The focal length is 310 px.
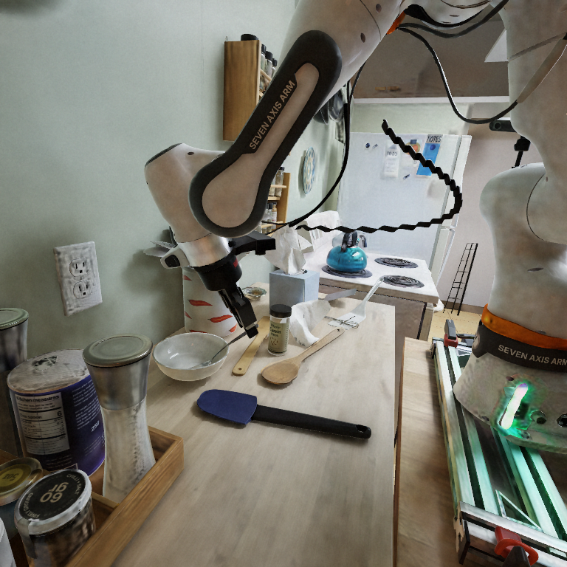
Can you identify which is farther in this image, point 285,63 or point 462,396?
point 462,396

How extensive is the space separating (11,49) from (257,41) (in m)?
0.552

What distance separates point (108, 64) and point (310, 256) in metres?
1.162

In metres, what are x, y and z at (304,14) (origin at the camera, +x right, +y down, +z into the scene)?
(0.024, -0.305, 0.346)

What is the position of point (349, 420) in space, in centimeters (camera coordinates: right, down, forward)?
(11.3, 23.4, 52.1)

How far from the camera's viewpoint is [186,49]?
0.652 metres

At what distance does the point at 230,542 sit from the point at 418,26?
2.185 feet

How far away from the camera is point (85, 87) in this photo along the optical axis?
465 mm

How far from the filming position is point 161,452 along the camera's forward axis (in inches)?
15.91

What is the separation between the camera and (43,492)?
27.3 centimetres

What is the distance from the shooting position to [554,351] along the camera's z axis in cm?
42.5

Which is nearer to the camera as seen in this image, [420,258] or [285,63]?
[285,63]

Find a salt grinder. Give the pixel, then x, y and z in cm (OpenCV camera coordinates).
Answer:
[119,394], at (-16.6, 11.2, 30.9)

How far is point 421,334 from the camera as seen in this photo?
128.0cm

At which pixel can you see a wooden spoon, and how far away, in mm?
(285,368), 648 mm

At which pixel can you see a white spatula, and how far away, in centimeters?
(356,311), 97.9 centimeters

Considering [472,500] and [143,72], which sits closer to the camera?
[472,500]

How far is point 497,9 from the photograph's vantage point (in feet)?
0.895

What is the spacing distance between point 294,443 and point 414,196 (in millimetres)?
1818

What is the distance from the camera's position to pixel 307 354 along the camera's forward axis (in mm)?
701
